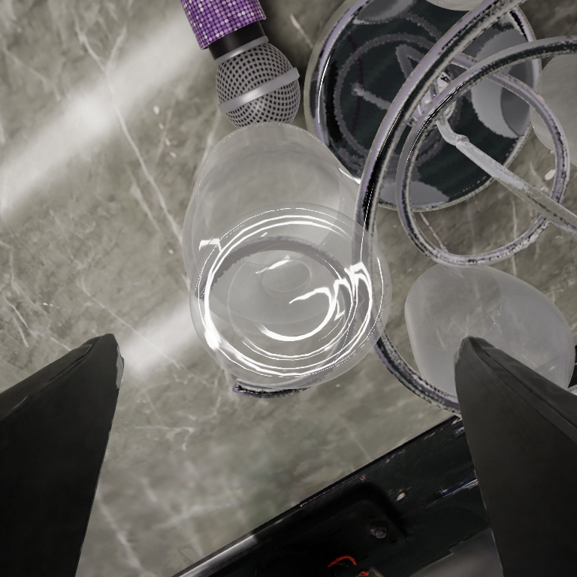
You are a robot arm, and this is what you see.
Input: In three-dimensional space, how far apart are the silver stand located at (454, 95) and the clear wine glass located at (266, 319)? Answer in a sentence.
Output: Going straight from the silver stand located at (454, 95) to the clear wine glass located at (266, 319) covers 10.8 cm.
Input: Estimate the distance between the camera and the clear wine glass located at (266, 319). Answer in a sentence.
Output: From the lens, the clear wine glass located at (266, 319) is about 15.8 cm away.
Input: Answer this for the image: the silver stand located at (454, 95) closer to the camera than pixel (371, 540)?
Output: yes
